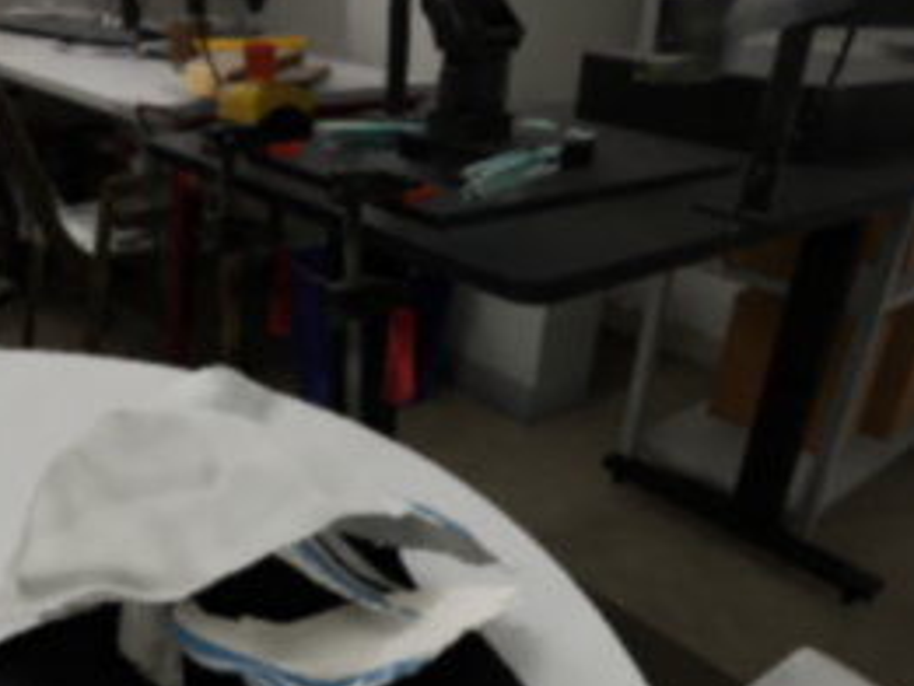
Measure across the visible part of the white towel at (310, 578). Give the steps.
True size ≈ 19.0 cm
Edge pixels: (45, 470), (458, 639)
Size in the image = √((458 − 45)² + (639 − 470)²) = 446 px
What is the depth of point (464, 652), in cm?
39.9
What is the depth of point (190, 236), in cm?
188.3
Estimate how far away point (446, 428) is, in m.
2.166
